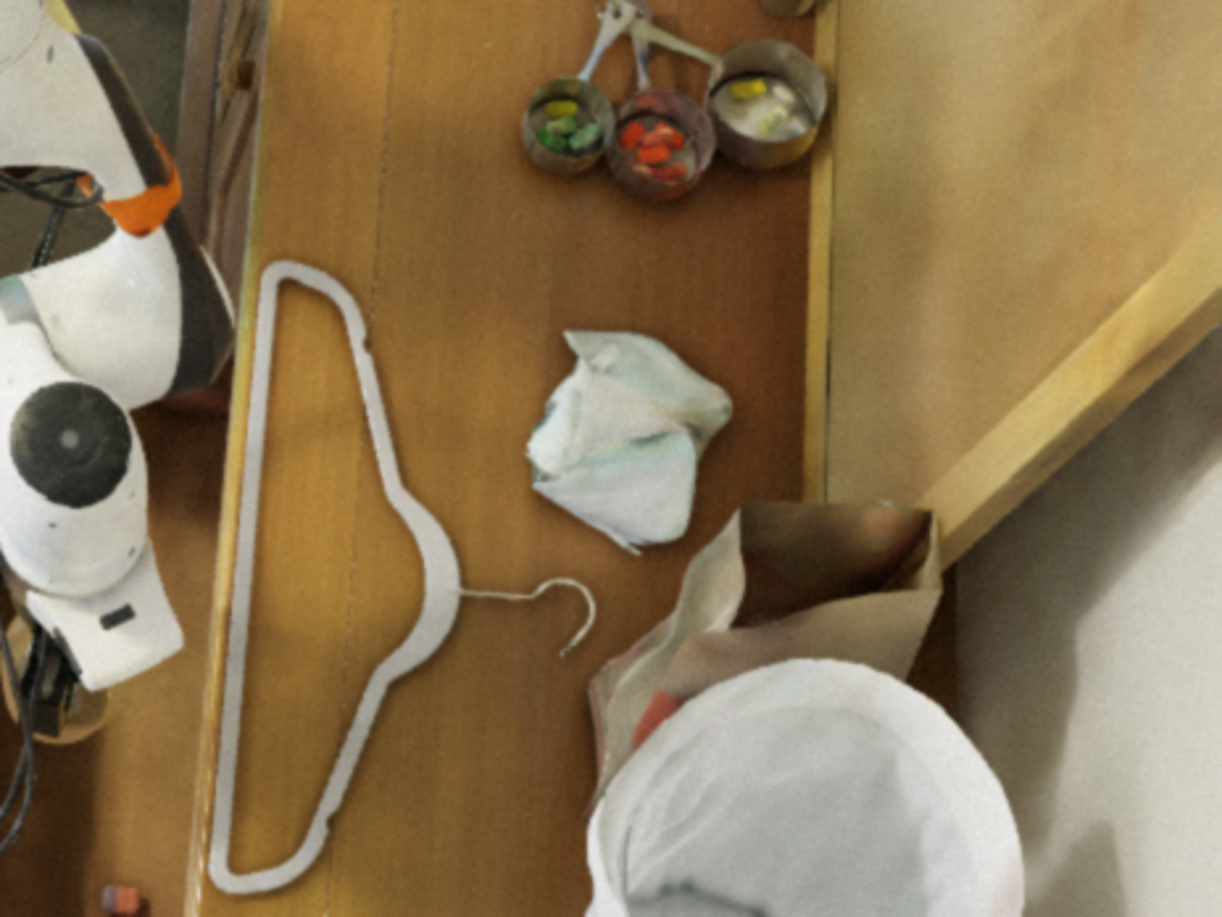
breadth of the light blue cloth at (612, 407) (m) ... 0.11
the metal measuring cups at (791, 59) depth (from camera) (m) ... 2.85
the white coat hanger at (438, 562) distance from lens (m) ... 2.67
